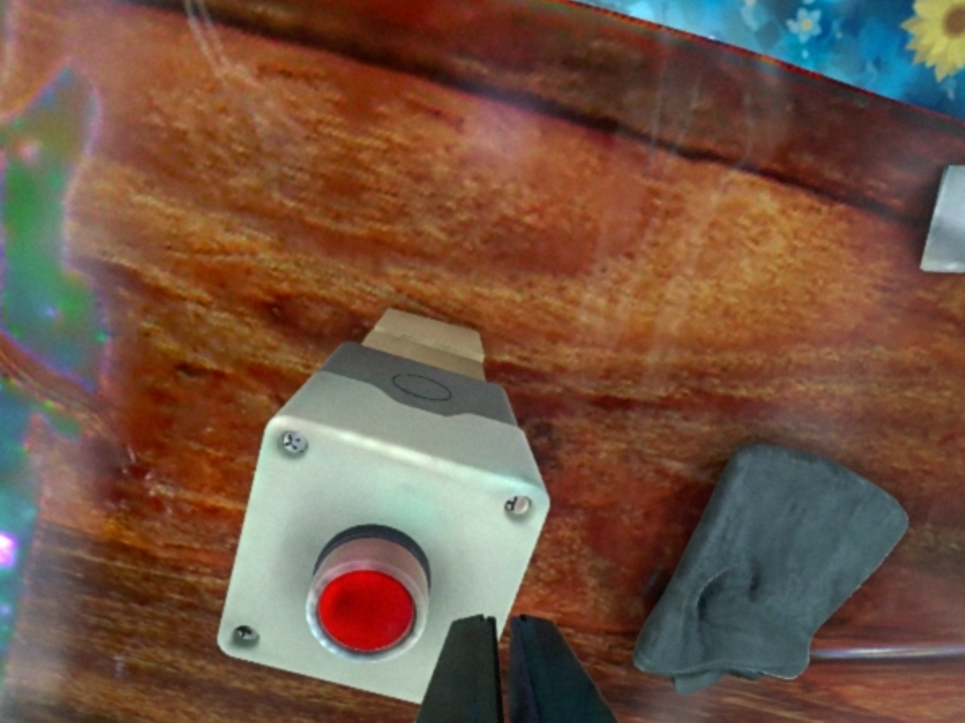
Aligning with the beige block seen at [394, 320]. Lateral correction? Vertical correction? -> left by 3.9 cm, up by 2.4 cm
Aligning with the point at [868, 4]. Lateral correction? Vertical correction? -> right by 22.7 cm, up by 19.8 cm
Aligning with the point at [242, 339]. Lateral correction? Vertical correction? -> left by 14.2 cm, up by 0.4 cm
Aligning with the point at [795, 668]. Lateral correction? Vertical correction? -> right by 23.7 cm, down by 22.9 cm
How far to the left or right of where the gripper is pointing is the dark grey pouch seen at [816, 529]? -> right by 23.3 cm
The beige block seen at [394, 320]: how far in front of the fingers, along the direction the hand points? -> 19.9 cm
Teleop check — nudging the hand 11 cm forward, would it still be short of the dark grey pouch seen at [816, 529]? True or false? -> true
How far does the point at [795, 668] lie from the point of view of this shot? -> 34.3 cm
